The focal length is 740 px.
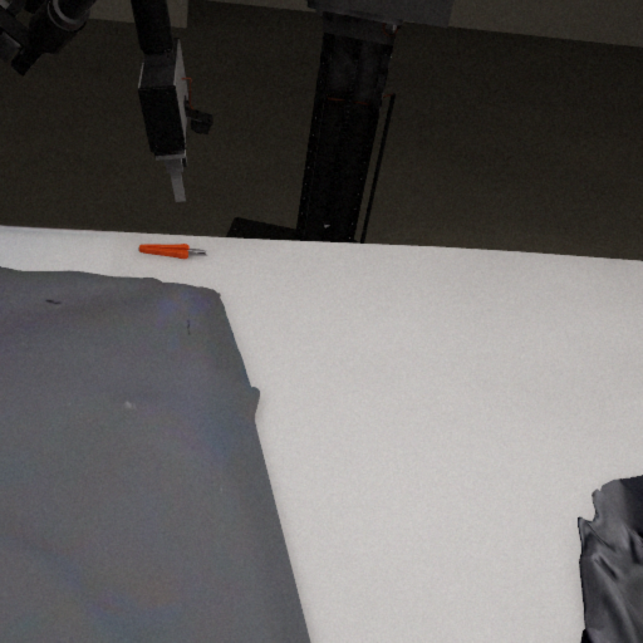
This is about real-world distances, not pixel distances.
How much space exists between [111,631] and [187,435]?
0.674 feet

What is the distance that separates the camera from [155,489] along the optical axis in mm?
715

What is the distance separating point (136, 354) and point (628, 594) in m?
0.59

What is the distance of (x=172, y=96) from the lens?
880 mm

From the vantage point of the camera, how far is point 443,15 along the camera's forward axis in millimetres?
1160

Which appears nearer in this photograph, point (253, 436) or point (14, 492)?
point (14, 492)

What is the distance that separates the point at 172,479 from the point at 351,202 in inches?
44.04

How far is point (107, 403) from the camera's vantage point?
0.77 meters

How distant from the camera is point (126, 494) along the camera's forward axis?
2.321 feet

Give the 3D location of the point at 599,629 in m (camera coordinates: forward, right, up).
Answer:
(0.735, 0.275, -0.304)

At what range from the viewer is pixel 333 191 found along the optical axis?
1687mm

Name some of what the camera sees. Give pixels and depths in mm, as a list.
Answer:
- orange handled thread snips (176, 253): 1114 mm

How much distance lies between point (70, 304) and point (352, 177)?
2.977ft

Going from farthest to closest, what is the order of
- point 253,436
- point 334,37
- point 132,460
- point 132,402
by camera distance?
point 334,37 > point 253,436 > point 132,402 > point 132,460

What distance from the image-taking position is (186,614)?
65.3 centimetres

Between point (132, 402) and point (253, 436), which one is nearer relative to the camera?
point (132, 402)

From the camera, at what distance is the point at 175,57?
0.94 m

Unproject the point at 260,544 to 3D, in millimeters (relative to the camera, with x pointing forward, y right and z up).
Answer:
(733, -60, -220)
